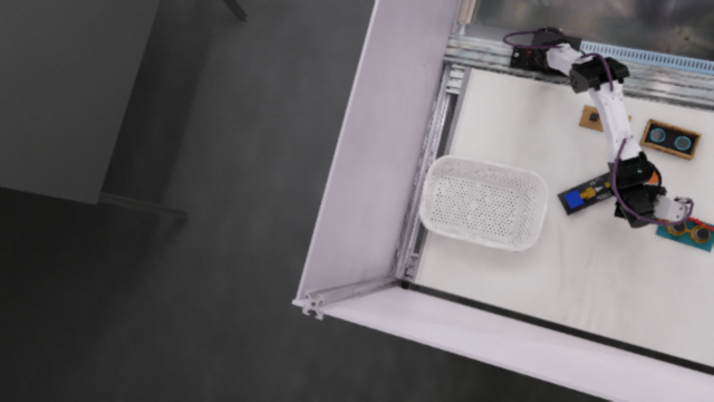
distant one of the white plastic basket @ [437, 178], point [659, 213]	the white plastic basket @ [437, 178]
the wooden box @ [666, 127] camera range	1.50 meters
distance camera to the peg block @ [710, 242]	1.45 meters
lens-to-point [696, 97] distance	1.51 meters
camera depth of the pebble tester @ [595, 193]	1.51 meters
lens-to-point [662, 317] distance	1.45 meters
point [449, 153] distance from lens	1.63 meters
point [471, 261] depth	1.57 meters
